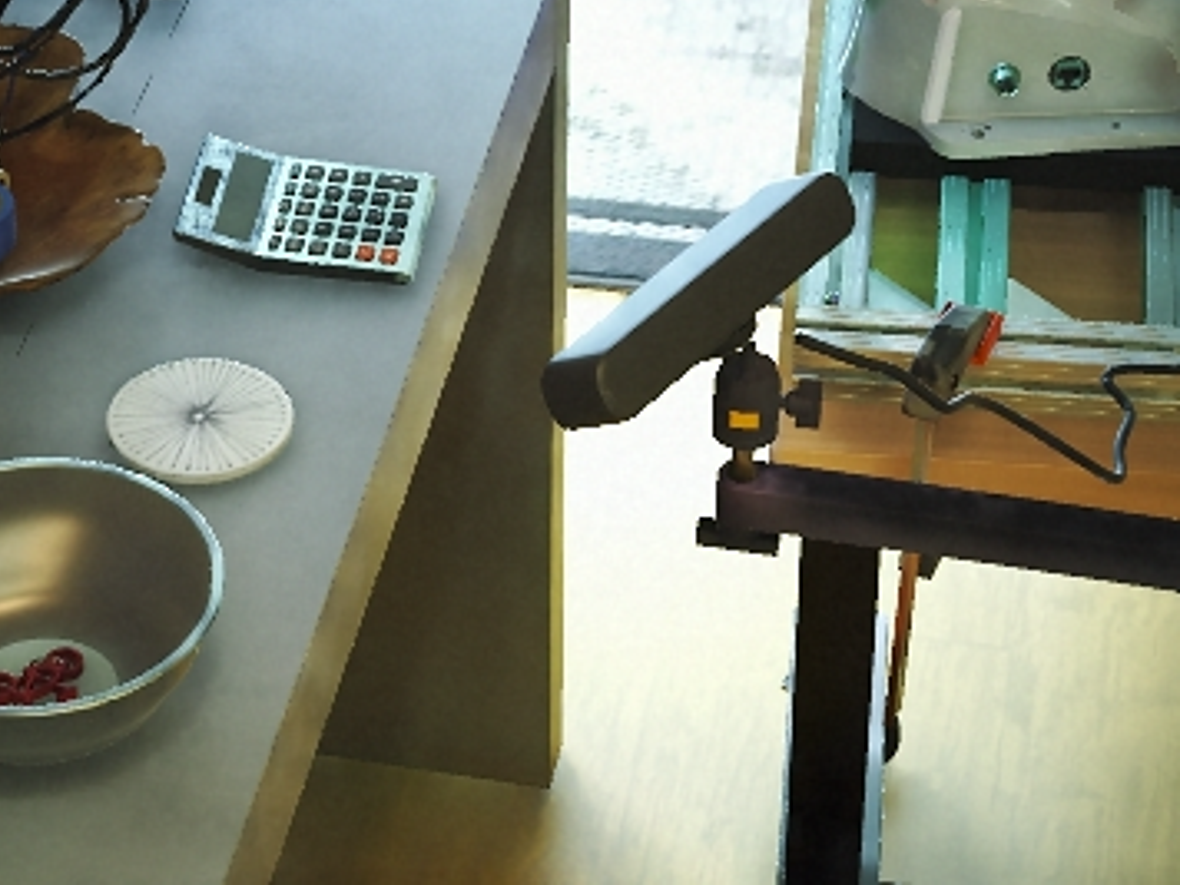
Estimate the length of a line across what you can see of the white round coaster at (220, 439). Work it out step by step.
Real size ≈ 10.5 cm
Edge pixels: (106, 420), (295, 420)
Size in the image = 295 − 106 = 189 px
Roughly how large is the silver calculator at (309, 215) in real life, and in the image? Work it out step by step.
Real size ≈ 14.2 cm
Edge pixels: (186, 194), (423, 236)
Size in the image = √((423 − 186)² + (236 − 194)²) = 241 px
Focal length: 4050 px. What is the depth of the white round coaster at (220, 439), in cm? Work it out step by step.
Distance = focal length × real size ÷ size in the image = 4050 × 10.5 ÷ 189 = 225.0 cm
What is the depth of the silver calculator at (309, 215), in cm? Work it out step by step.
Distance = focal length × real size ÷ size in the image = 4050 × 14.2 ÷ 241 = 238.6 cm
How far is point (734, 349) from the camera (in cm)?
160.2
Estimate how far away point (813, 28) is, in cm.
250.9
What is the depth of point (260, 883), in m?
2.072
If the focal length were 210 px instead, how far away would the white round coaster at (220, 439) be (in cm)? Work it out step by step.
Distance = focal length × real size ÷ size in the image = 210 × 10.5 ÷ 189 = 11.7 cm
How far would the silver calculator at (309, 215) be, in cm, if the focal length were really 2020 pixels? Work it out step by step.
Distance = focal length × real size ÷ size in the image = 2020 × 14.2 ÷ 241 = 119.0 cm
